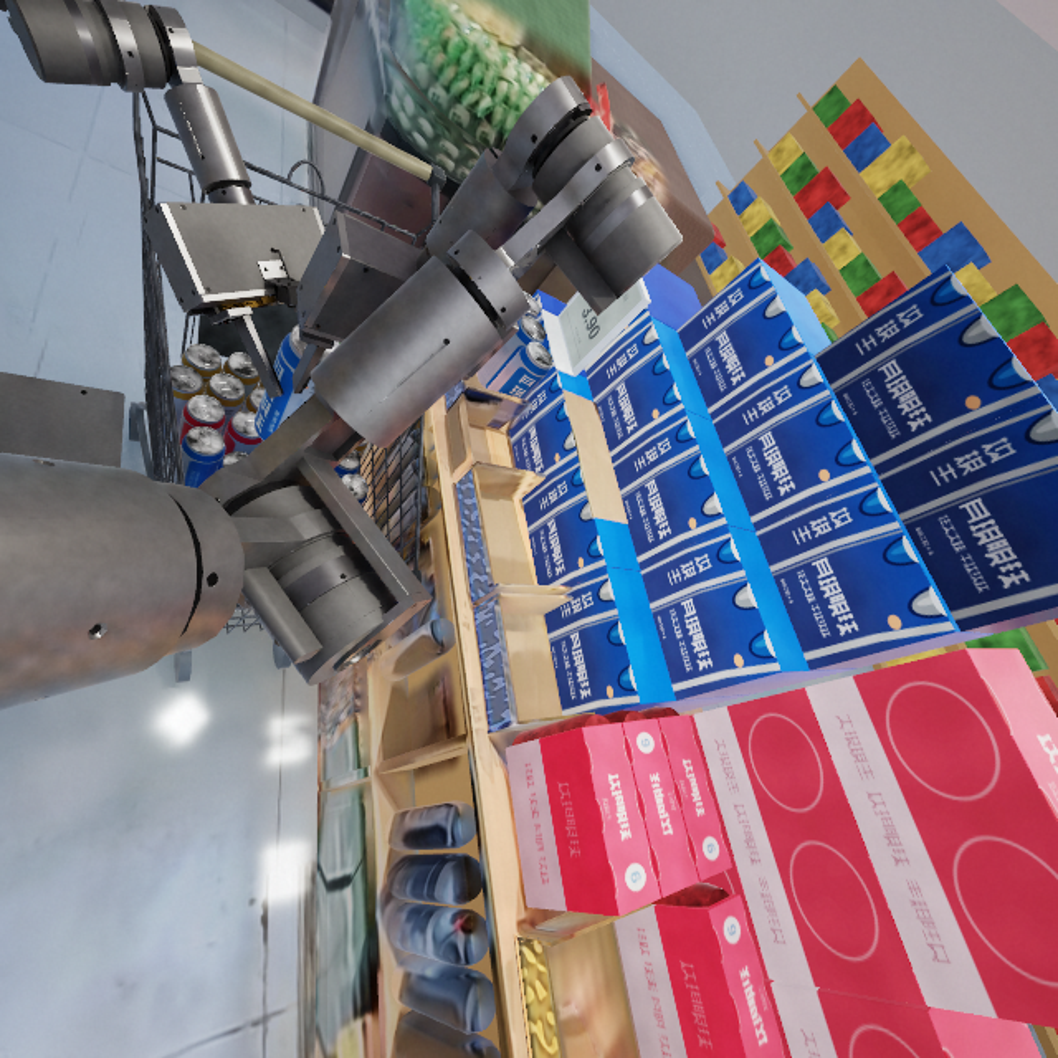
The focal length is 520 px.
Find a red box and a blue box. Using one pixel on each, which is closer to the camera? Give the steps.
Red box: pixel (572, 838), depth: about 60.5 cm
Blue box: pixel (824, 564), depth: about 67.0 cm
Comparison: 60.5 < 67.0
Answer: red box
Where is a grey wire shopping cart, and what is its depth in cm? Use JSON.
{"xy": [159, 356], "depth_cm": 77.0}
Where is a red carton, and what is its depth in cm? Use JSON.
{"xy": [834, 928], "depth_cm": 56.7}
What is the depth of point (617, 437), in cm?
90.5
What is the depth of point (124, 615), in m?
0.201
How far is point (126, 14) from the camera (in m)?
0.434
